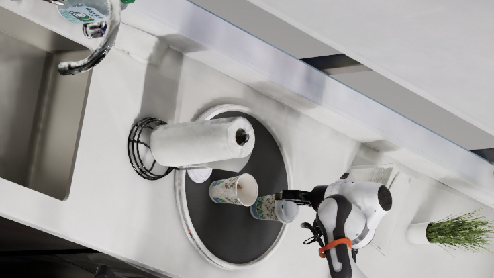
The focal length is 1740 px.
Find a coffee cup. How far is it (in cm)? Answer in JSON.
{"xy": [249, 184], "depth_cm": 471.8}
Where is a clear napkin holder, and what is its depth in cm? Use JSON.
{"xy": [372, 170], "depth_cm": 514.2}
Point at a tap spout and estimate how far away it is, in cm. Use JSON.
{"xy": [116, 4], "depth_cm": 399.0}
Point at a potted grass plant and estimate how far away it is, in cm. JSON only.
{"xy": [448, 230], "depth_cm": 534.8}
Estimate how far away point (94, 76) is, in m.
4.437
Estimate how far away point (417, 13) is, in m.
4.360
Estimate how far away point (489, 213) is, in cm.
579.5
